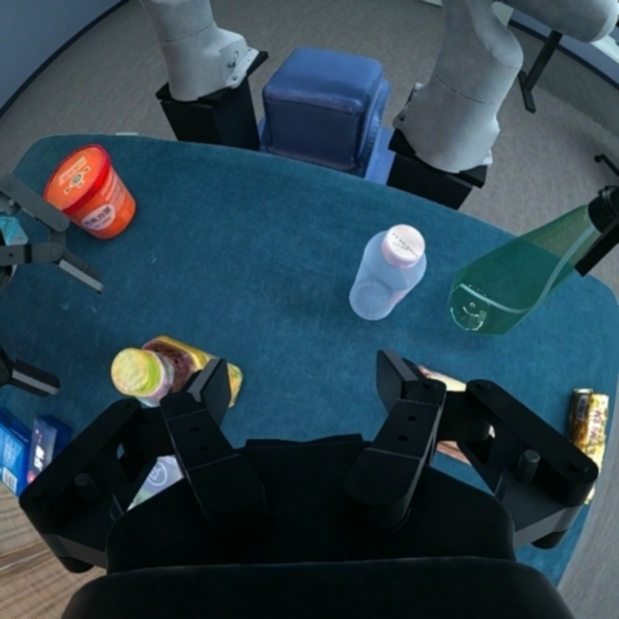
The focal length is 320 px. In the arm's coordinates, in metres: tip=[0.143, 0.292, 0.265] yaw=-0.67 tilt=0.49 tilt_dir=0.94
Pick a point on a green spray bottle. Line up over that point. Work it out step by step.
Green spray bottle: at (494, 289)
Where the gripper would land: (309, 386)
Gap right in the picture ≈ 0.187 m
Gap up in the picture ≈ 0.070 m
Picture right, in the arm's axes = (cos(yaw), sin(yaw)) = (cos(-0.67), sin(-0.67)) = (0.784, -0.621)
Picture up, in the arm's axes = (-sin(yaw), cos(yaw)) = (0.621, 0.784)
Move = gap right × picture right + gap up × picture up = 0.187 × (0.784, -0.621) + 0.070 × (0.621, 0.784) = (0.190, -0.061) m
Goal = tip + move = (0.143, 0.292) + (0.190, -0.061) = (0.333, 0.231) m
Length of the move = √(0.190² + (-0.061)²) = 0.200 m
Lined up before the move (within 0.02 m)? 0.200 ≥ 0.02, so no
